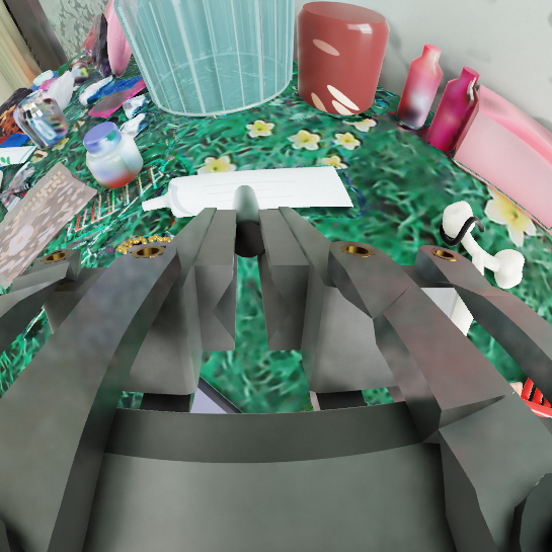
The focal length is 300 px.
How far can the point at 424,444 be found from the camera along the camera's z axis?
0.067ft

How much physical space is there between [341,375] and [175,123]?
33.7 centimetres

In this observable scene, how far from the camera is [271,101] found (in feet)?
1.02

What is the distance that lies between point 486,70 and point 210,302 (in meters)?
0.40

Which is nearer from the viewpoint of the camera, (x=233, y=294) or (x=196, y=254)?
(x=196, y=254)

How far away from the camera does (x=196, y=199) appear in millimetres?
215

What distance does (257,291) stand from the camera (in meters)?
0.21

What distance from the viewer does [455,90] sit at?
0.22 meters

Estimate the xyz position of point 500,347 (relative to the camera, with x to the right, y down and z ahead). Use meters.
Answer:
(0.189, 0.055, 0.195)

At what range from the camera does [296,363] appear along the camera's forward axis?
19.2 cm

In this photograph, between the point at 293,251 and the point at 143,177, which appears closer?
the point at 293,251

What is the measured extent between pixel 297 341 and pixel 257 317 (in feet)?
0.46

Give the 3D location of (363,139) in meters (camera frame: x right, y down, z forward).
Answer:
(0.094, -0.144, 0.285)

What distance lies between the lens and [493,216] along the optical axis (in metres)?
0.25

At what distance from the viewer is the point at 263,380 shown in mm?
187

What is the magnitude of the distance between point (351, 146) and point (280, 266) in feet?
0.88
